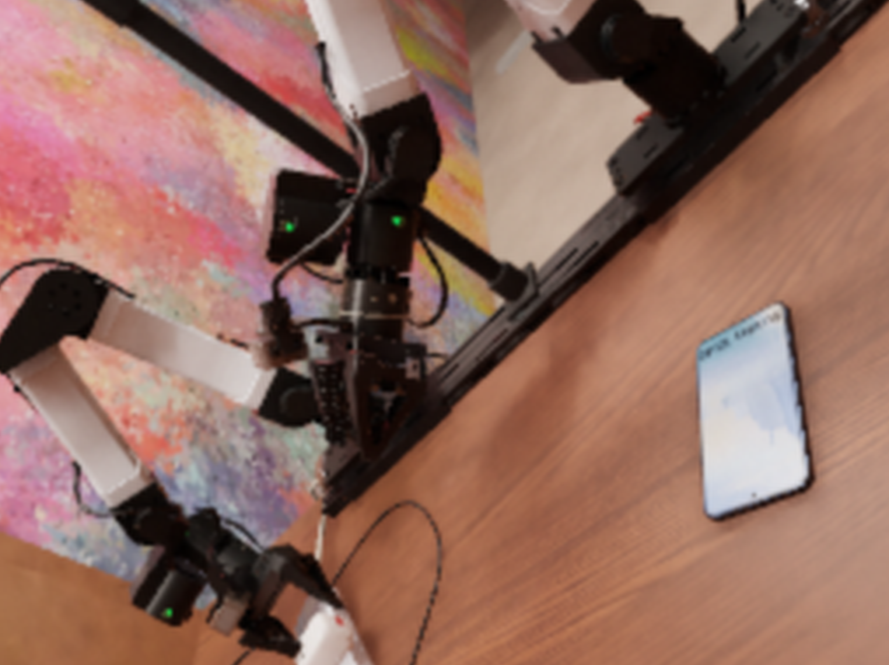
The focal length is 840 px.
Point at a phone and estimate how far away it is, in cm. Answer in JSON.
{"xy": [768, 435], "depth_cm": 55.1}
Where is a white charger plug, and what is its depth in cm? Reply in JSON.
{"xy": [320, 656], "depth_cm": 83.2}
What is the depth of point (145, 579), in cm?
94.6
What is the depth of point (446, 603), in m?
0.79
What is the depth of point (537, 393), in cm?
82.7
